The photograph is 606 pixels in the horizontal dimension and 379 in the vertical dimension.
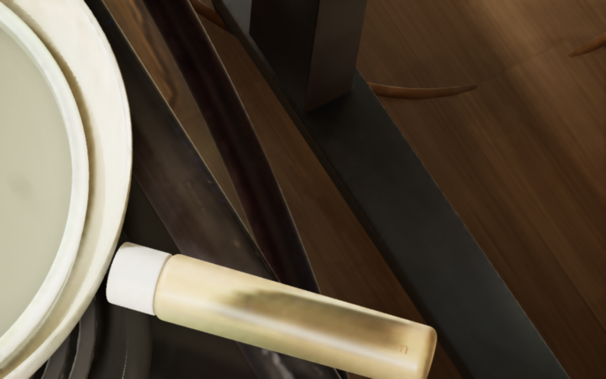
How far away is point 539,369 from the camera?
5.772 feet

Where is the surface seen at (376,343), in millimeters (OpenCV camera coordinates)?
(31, 66, 818)

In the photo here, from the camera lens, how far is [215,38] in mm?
2013

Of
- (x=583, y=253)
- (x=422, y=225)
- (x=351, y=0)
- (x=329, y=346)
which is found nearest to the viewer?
(x=329, y=346)

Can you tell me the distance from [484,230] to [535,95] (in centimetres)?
16.8

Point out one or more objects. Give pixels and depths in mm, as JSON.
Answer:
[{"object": "pan", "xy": [284, 316], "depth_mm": 826}, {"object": "dark curved bar", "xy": [276, 228], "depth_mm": 996}]

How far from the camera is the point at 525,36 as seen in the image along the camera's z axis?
2.041m

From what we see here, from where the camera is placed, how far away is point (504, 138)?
6.513 feet

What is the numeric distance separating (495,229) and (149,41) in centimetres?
41.0

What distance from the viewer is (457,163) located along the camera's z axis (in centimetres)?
196.9

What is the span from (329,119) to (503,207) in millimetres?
219

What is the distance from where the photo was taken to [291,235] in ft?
3.266

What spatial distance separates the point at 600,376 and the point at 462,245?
204mm

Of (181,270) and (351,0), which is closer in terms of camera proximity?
(181,270)

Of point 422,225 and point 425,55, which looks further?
point 425,55

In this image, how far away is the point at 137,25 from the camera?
2014 mm

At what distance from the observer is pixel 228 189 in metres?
1.938

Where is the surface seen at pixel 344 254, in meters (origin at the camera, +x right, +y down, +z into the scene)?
(0.042, 0.065, 1.916)
